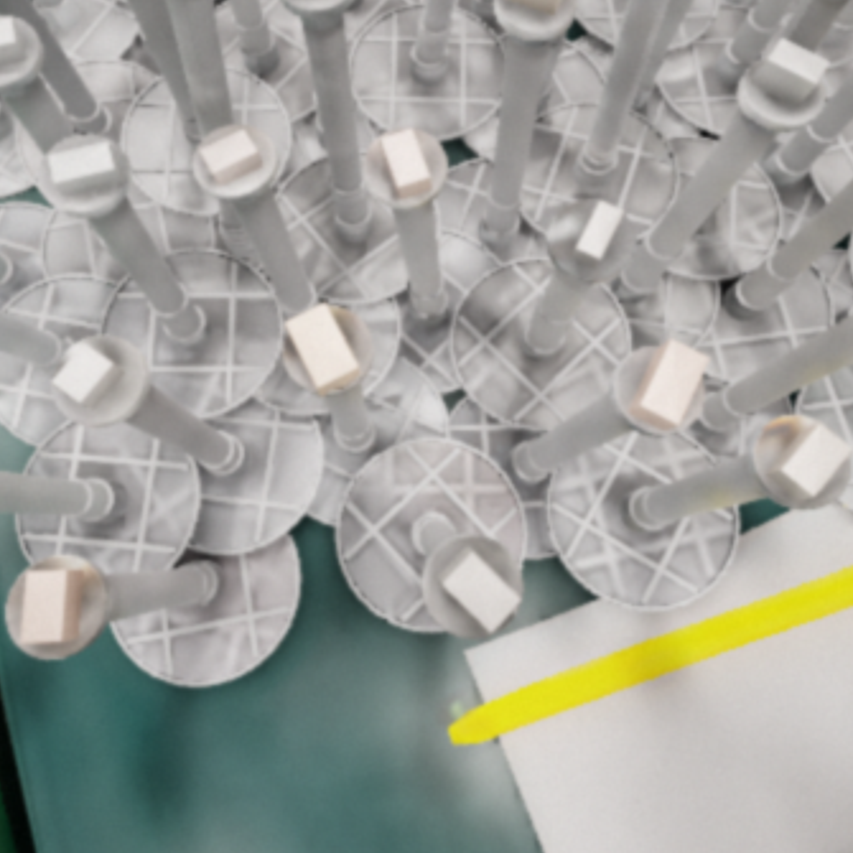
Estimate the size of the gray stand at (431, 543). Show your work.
True size ≈ 9.6 cm
Edge pixels: (431, 438), (431, 631)
Apparent size = 631 - 438 = 193 px
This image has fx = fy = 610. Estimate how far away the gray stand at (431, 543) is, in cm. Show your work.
Distance from the camera = focal length × true size / apparent size = 610 × 9.6 / 193 = 30.3 cm
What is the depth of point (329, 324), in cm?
18.0
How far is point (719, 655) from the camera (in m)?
0.298
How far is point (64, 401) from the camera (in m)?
0.179
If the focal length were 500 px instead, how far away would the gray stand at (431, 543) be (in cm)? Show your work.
Distance from the camera = focal length × true size / apparent size = 500 × 9.6 / 193 = 24.9 cm
